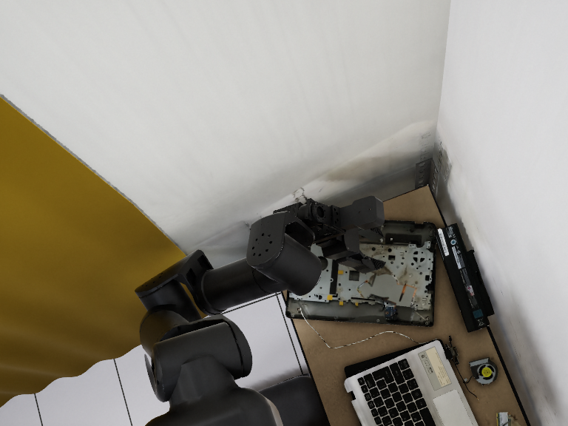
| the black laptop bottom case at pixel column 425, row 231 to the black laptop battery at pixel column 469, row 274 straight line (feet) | 0.4 |
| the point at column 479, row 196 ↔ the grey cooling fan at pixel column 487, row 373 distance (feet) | 1.3 |
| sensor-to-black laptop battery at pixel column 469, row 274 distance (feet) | 5.4 |
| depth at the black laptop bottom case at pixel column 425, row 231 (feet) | 5.5 |
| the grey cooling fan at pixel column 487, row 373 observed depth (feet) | 5.2 |
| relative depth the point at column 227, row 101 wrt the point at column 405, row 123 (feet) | -1.2 |
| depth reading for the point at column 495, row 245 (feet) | 4.6 |
